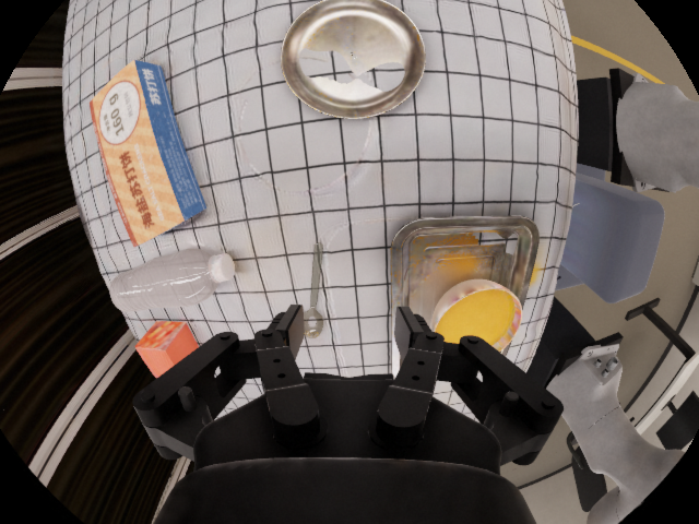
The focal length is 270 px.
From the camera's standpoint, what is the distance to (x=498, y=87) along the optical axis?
0.212 m

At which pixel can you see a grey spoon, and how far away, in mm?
(309, 334), 346 mm

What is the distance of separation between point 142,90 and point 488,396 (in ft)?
1.179

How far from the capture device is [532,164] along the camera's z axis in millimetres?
245

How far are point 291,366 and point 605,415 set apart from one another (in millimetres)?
565

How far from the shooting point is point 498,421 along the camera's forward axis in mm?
64

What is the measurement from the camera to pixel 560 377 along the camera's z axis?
381mm

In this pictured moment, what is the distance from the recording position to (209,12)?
0.172m

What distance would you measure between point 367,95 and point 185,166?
8.19 inches

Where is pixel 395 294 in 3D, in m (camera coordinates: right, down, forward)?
(0.053, 0.037, 0.303)

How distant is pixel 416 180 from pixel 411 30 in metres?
0.160

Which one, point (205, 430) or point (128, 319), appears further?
point (128, 319)

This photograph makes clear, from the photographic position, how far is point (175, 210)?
0.754 ft

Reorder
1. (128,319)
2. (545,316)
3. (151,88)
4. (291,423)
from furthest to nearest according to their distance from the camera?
(128,319) > (545,316) > (151,88) > (291,423)

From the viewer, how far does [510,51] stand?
0.190 metres

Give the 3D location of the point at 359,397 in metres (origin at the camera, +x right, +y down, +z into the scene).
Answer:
(0.003, 0.041, 0.074)

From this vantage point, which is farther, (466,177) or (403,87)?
(466,177)

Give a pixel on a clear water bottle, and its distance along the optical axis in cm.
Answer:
(160,282), 25.9 cm

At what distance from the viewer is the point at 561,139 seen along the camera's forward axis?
0.227 metres

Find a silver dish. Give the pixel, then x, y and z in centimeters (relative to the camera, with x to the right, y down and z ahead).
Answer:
(336, 26), at (-1.2, -23.3, 19.1)
